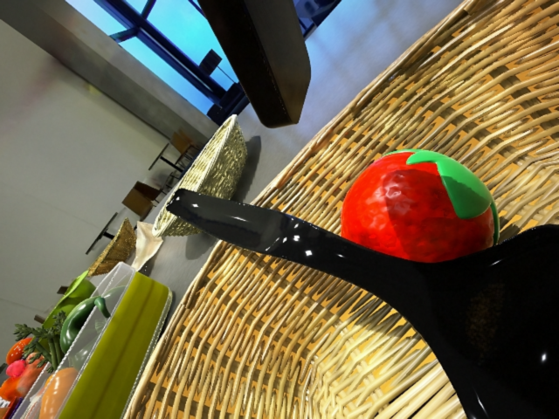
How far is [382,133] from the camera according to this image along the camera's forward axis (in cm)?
10.3

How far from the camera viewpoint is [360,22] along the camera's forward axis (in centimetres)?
33.6

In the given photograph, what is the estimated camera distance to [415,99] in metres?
0.098

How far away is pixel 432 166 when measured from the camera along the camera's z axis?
6.7cm

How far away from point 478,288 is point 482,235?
0.013m

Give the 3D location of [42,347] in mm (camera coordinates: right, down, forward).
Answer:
(-249, 145, 263)

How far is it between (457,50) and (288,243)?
9.0 cm

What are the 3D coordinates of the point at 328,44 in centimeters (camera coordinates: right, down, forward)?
(7.8, -26.3, 39.7)

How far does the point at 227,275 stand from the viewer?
0.373 feet

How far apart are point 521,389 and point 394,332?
0.124 ft

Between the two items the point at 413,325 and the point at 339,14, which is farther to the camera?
the point at 339,14

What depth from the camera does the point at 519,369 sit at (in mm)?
54

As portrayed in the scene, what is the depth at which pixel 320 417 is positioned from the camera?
0.092 metres

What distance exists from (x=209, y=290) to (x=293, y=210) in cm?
5.2

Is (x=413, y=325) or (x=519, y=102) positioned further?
(x=519, y=102)

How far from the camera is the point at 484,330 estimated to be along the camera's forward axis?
0.059 m

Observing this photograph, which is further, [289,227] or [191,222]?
[191,222]
